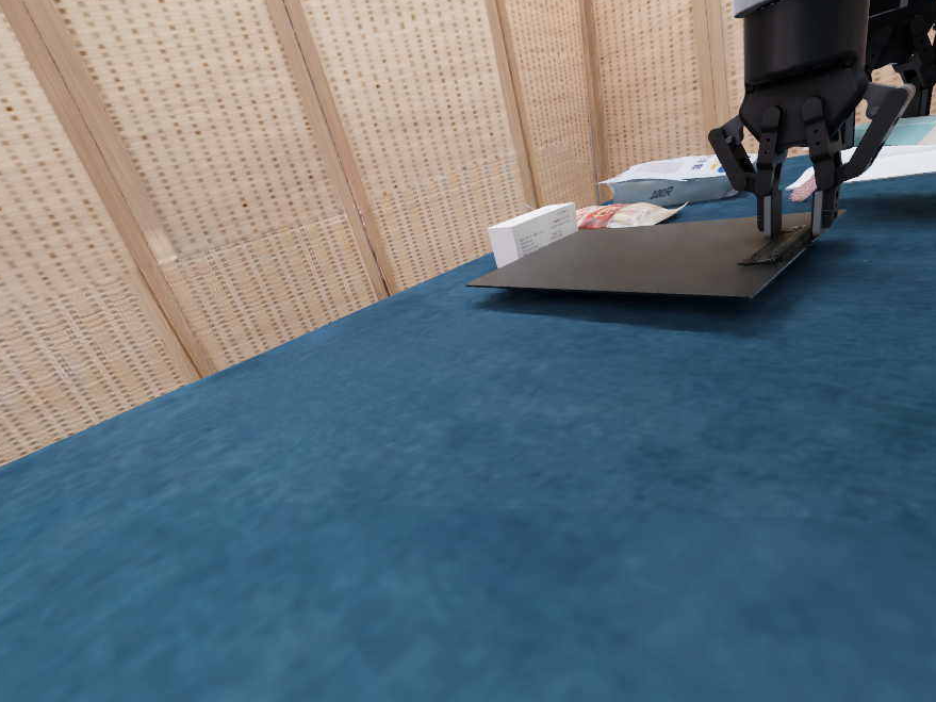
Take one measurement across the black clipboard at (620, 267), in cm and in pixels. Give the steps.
True span: about 32.3 cm
Edge pixels: (472, 280), (800, 253)
Span in the image = sqrt((800 - 472)^2 + (280 - 253)^2) = 329 px
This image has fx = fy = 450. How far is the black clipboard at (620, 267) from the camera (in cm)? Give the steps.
Depth = focal length * true span / span in the image = 450 * 32.3 / 329 = 44.2 cm
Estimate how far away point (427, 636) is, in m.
0.169
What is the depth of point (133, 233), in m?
0.947
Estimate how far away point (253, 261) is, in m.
1.074
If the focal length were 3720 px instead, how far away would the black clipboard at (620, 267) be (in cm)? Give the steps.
Depth = focal length * true span / span in the image = 3720 * 32.3 / 329 = 365.2 cm
